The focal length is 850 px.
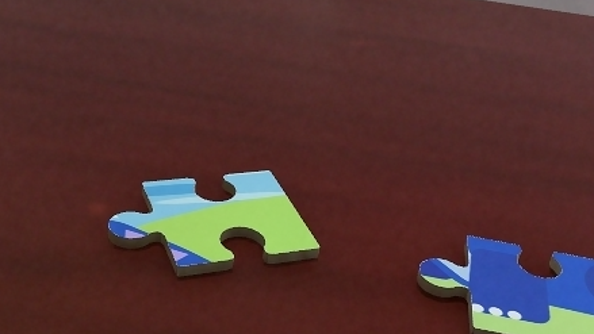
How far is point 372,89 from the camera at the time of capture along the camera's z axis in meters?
0.242

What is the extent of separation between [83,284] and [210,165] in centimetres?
5.0

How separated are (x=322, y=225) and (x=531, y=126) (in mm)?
84

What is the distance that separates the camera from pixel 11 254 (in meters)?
0.158

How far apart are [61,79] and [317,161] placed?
0.238ft

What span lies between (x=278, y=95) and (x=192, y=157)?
43 mm

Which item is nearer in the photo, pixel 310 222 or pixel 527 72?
pixel 310 222

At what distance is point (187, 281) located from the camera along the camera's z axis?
159 millimetres

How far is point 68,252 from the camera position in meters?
0.161

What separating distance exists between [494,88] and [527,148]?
0.035m

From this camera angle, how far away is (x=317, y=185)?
194 millimetres

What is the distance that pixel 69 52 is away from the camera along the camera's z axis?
0.776ft

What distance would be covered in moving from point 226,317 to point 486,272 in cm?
5.3

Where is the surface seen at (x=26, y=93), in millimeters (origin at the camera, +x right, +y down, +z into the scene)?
(-68, -18, 212)

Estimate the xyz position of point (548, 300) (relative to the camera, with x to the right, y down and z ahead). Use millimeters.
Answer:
(48, 26, 163)

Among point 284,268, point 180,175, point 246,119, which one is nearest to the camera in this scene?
point 284,268

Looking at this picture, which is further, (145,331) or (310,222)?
(310,222)

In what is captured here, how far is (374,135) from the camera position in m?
0.219

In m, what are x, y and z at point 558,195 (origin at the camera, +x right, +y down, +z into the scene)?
(0.063, 0.007, 0.205)

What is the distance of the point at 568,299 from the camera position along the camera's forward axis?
16.5 centimetres

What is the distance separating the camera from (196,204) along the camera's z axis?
0.175 meters

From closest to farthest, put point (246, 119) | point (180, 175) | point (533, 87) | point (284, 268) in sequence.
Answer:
1. point (284, 268)
2. point (180, 175)
3. point (246, 119)
4. point (533, 87)

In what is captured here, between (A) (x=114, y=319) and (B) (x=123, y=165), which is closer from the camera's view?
(A) (x=114, y=319)
